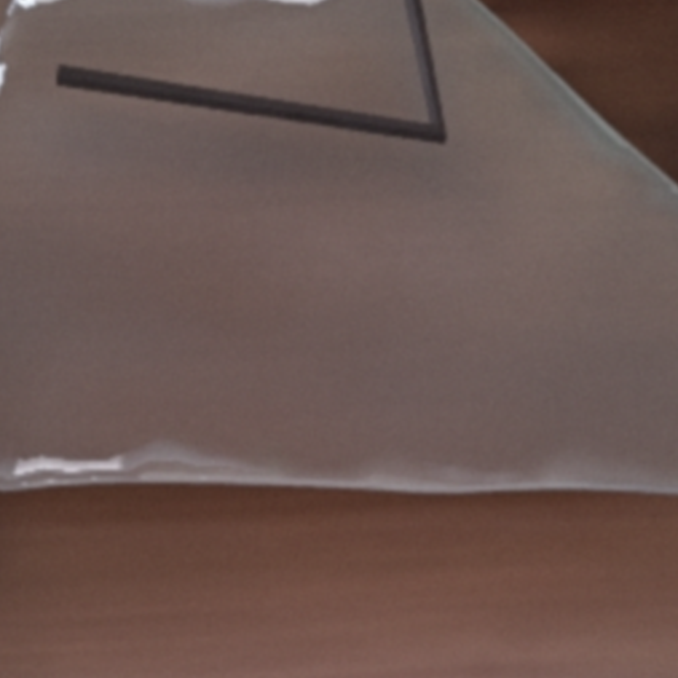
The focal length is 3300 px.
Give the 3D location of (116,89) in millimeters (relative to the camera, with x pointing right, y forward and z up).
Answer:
(-25, 377, 28)

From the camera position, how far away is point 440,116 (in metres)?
0.376

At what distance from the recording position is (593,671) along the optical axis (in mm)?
333

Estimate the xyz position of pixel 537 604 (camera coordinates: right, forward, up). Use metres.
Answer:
(0.020, 0.338, -0.027)

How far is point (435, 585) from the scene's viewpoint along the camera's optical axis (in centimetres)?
33.9

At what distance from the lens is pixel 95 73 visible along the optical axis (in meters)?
0.377

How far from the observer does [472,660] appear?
0.333 meters

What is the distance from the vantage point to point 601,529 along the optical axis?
1.132 feet

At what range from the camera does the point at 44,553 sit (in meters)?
0.340

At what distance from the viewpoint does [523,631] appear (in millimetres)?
336
